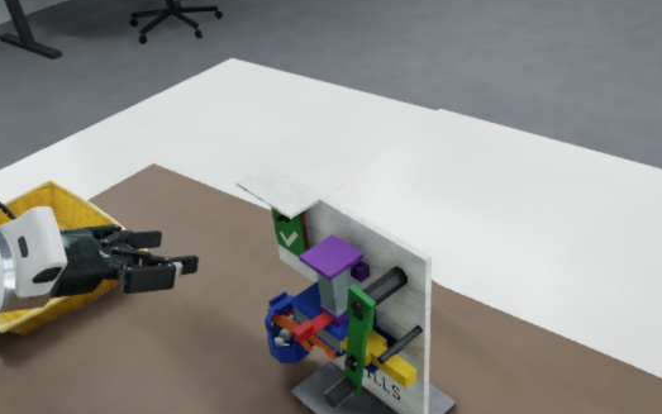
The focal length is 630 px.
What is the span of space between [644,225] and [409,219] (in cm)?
47.3

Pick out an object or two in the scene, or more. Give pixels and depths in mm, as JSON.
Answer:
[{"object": "blue octagonal container", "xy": [284, 353], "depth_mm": 969}, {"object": "hopper", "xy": [333, 260], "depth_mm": 757}, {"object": "lever", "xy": [346, 385], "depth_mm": 815}]

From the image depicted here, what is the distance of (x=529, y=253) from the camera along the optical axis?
120.7 centimetres

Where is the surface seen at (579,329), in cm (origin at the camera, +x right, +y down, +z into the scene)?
(42.1, 20.9, 103.9)

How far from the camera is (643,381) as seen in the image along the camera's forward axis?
93.9 cm

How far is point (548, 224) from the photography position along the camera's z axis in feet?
4.18

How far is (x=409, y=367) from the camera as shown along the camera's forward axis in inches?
29.83

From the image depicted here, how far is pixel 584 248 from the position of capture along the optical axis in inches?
47.46

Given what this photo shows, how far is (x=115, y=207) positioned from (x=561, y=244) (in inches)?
38.19

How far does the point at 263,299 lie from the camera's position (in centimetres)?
116.4

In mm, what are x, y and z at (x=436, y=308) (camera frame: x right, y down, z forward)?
(187, 180, 1099)

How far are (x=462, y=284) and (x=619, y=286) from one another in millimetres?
281

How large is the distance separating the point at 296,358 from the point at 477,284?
1.249 ft

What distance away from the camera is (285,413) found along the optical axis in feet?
3.13

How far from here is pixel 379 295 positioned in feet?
2.34
